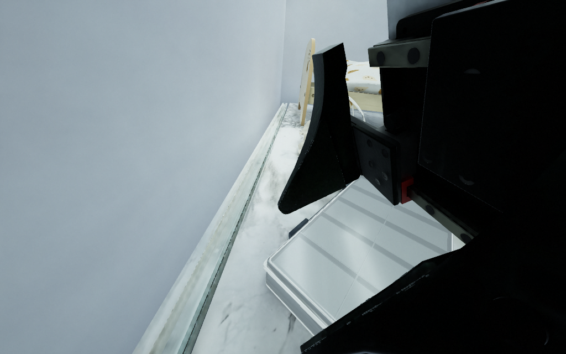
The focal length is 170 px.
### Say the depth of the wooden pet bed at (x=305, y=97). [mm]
Maybe 559 millimetres.

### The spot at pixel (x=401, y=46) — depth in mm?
I'd say 69 millimetres.

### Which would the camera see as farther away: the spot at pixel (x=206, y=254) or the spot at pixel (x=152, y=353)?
The spot at pixel (x=206, y=254) is the farther one.

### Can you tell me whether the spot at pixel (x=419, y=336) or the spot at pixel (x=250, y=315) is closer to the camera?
the spot at pixel (x=419, y=336)

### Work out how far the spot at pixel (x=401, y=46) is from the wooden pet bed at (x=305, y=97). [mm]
Somewhere around 532 millimetres.

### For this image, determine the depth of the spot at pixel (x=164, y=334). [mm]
131 millimetres from the camera.

